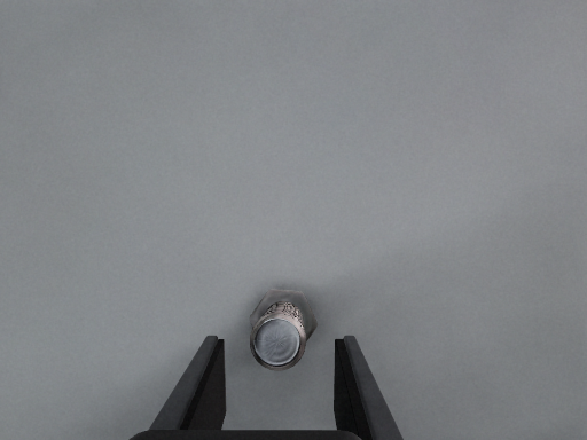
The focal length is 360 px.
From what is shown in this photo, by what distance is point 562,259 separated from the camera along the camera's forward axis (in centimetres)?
18.8

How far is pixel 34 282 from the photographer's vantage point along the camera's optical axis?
18.8 centimetres

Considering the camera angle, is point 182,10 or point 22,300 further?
point 182,10

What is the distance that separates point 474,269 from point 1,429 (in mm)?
253

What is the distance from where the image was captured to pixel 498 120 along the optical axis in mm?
200

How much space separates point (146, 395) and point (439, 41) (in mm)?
252

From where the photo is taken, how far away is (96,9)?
213mm

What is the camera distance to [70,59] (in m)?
0.208

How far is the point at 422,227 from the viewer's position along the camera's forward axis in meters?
0.191

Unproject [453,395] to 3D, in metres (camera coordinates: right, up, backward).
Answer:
(0.080, -0.088, -0.178)

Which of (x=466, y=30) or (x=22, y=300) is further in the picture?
(x=466, y=30)

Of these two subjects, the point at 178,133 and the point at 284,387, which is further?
the point at 178,133

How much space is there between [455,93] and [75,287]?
0.770 feet

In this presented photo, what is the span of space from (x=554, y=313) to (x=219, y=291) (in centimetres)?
17.4

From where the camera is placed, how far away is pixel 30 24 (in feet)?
0.694

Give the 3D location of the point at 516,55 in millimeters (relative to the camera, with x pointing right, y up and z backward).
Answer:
(130, 96, -206)

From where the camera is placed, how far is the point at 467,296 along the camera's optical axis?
0.185 m

